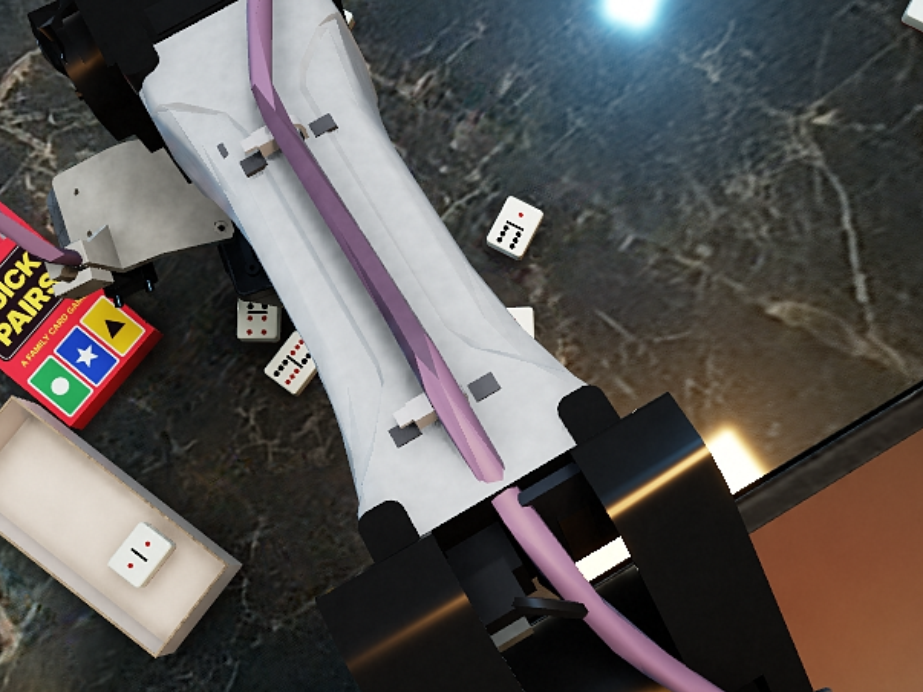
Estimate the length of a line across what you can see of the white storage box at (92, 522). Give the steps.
Real span ≈ 6.4 cm
Edge pixels: (50, 575), (129, 476)
Span in the image = √((129 − 50)² + (575 − 476)²) = 127 px
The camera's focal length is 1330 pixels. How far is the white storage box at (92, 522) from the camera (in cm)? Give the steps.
Depth = focal length × real span / span in the image = 1330 × 6.4 / 127 = 67.0 cm
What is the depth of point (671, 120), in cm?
75.6
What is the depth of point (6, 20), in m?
0.76
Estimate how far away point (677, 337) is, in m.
0.74
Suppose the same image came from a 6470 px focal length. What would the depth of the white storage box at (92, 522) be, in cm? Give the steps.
Depth = focal length × real span / span in the image = 6470 × 6.4 / 127 = 326.0 cm
